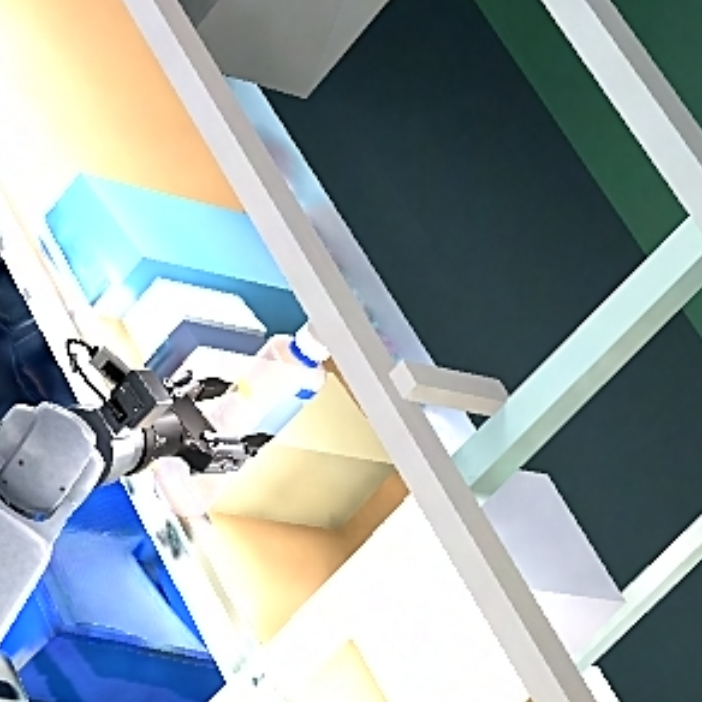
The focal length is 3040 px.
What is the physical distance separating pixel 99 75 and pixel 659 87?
40.57 inches

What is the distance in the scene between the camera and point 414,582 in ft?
9.797

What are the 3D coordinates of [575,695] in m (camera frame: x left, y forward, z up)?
(-0.186, 2.501, -0.285)

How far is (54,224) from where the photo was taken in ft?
10.593

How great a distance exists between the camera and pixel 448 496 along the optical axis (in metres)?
2.609

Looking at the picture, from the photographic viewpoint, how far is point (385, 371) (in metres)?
2.703

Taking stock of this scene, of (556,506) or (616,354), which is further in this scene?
(556,506)

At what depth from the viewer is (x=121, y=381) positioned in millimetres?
2686

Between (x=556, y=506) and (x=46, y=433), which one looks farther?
(x=556, y=506)

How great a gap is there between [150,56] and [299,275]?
999 millimetres

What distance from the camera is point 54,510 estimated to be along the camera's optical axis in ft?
8.698

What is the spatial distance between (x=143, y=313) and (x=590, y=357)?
62.8 centimetres

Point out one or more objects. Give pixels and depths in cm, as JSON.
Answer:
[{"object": "water bottle", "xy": [294, 381], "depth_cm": 283.8}]

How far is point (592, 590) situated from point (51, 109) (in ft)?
2.928

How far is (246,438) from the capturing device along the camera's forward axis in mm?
2847

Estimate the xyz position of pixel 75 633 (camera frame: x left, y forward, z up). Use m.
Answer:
(0.316, 3.475, -0.324)

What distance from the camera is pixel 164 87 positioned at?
3666 millimetres

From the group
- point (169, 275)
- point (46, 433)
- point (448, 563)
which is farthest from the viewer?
point (169, 275)
